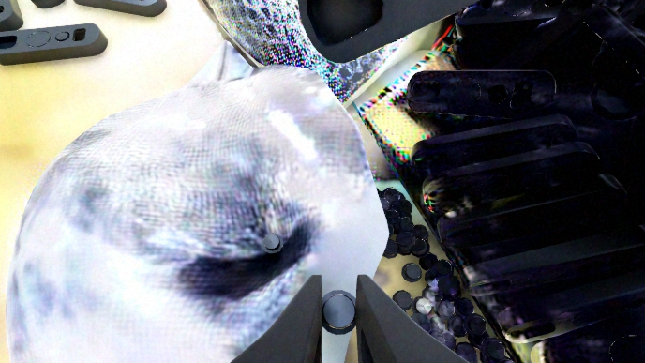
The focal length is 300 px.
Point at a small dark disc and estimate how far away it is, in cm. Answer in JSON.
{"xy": [477, 333], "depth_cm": 16.9}
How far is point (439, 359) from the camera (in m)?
0.041
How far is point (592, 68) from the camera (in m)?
0.165
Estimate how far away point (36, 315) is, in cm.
13.0
